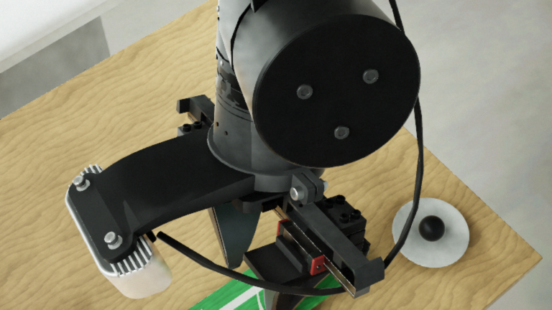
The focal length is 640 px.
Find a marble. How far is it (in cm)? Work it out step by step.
Pixel: (434, 229)
Opposite edges: (418, 228), (445, 228)
Apparent size = 445 - 418 = 27 px
True size ~ 1.8 cm
Distance from the camera = focal length * true size / apparent size = 640 * 1.8 / 27 = 42.7 cm
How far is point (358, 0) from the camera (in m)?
0.219
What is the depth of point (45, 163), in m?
0.481
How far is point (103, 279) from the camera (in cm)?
43.2
